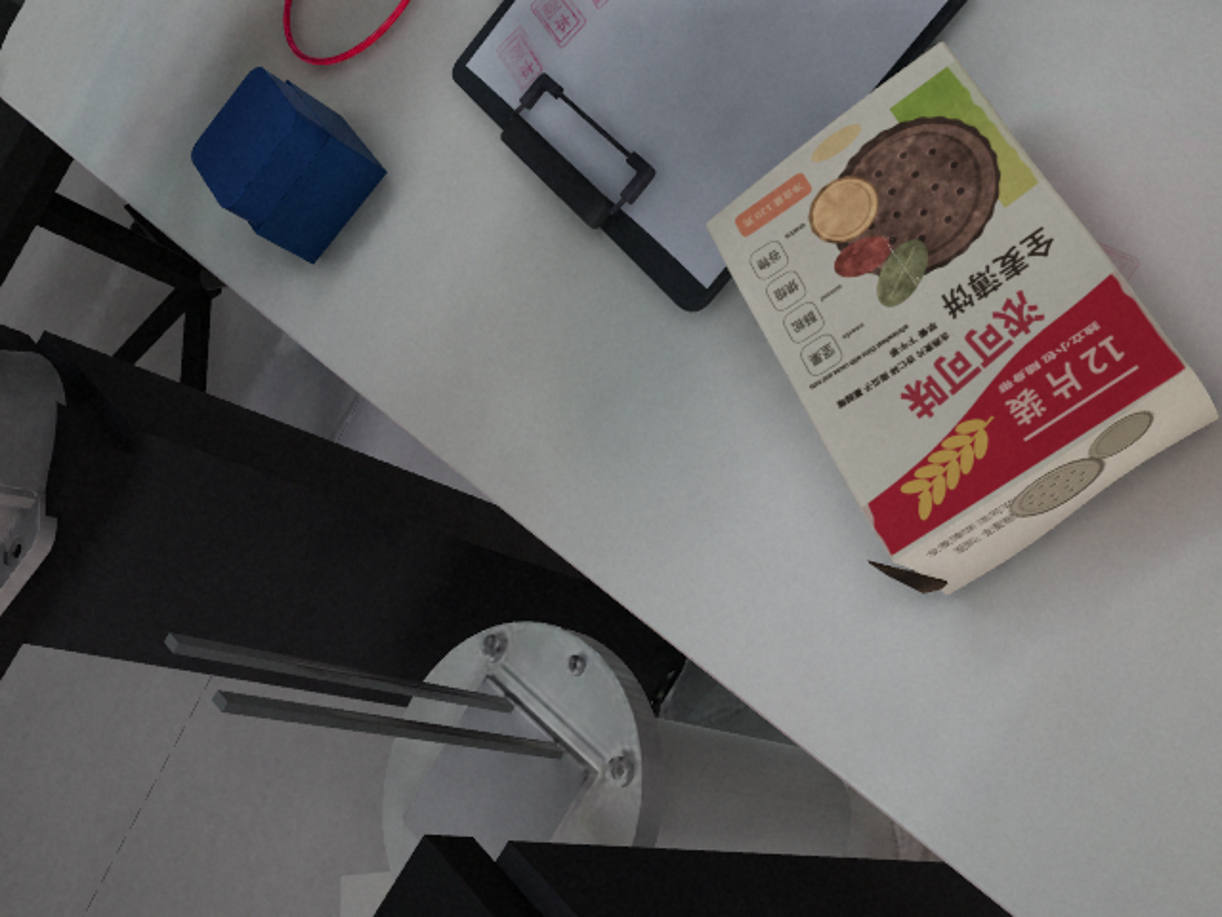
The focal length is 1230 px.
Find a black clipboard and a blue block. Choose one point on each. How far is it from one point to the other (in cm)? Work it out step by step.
Black clipboard: pixel (667, 276), depth ≈ 49.8 cm
Blue block: pixel (256, 148), depth ≈ 58.9 cm
Offset in the image plane ≈ 21.3 cm
Depth offset = 58.9 − 49.8 = 9.1 cm
Total distance = √(offset in the image plane² + depth offset²) = √(21.3² + 9.1²) = 23.2 cm
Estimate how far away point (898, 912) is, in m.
0.671
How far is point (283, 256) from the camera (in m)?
0.649
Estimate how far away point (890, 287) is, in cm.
39.0
